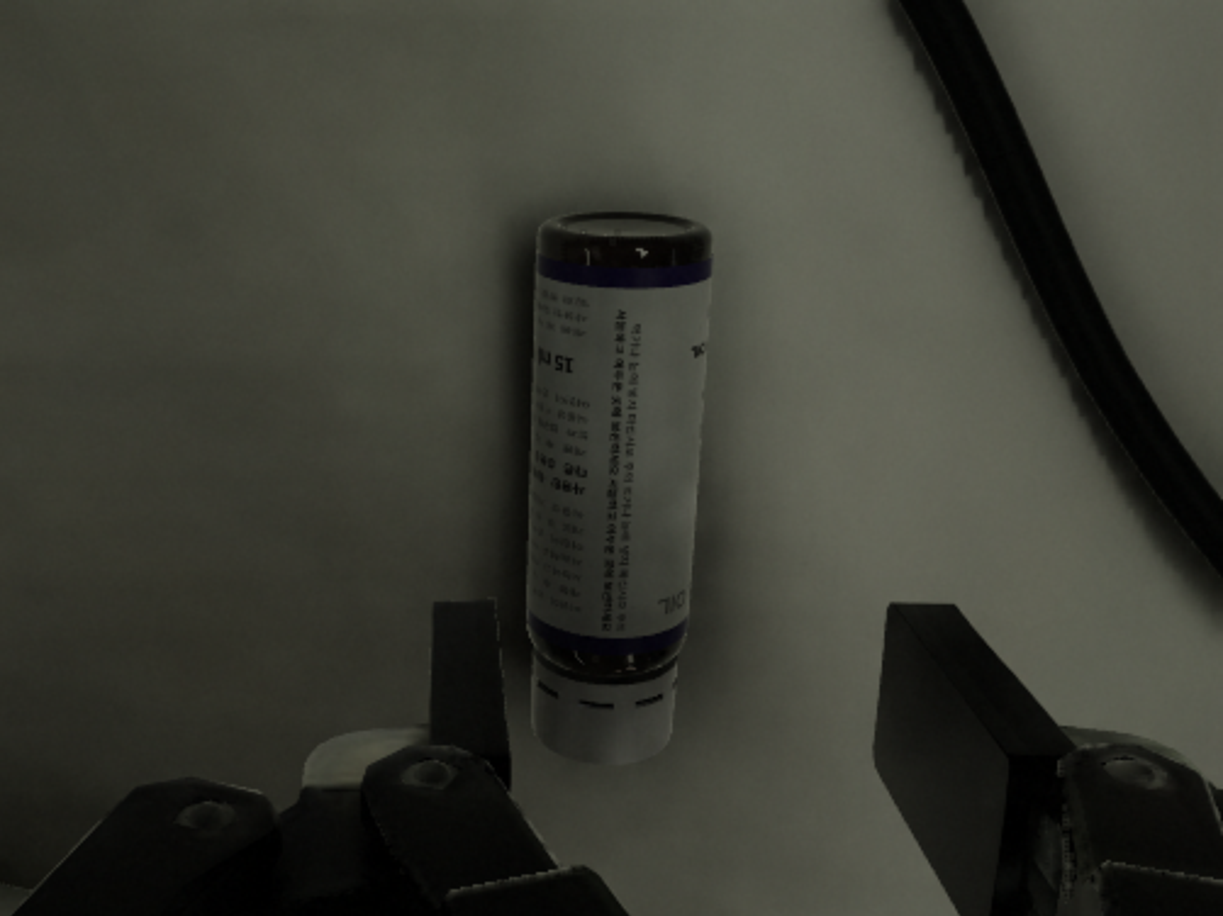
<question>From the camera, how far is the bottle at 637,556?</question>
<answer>19.8 cm</answer>
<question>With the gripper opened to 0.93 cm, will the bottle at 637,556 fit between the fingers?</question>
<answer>No</answer>
